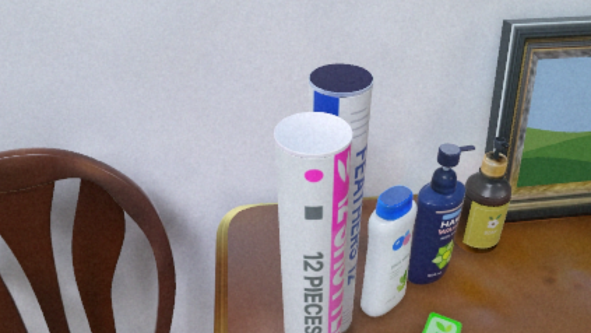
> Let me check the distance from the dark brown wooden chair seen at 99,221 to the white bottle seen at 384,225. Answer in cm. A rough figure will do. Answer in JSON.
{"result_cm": 43}
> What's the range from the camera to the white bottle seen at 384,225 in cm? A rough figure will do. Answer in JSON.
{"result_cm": 69}
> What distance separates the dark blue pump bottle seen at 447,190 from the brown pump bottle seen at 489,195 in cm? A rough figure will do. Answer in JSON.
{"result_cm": 12}
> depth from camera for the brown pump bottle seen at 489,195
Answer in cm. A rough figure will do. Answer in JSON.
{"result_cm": 82}
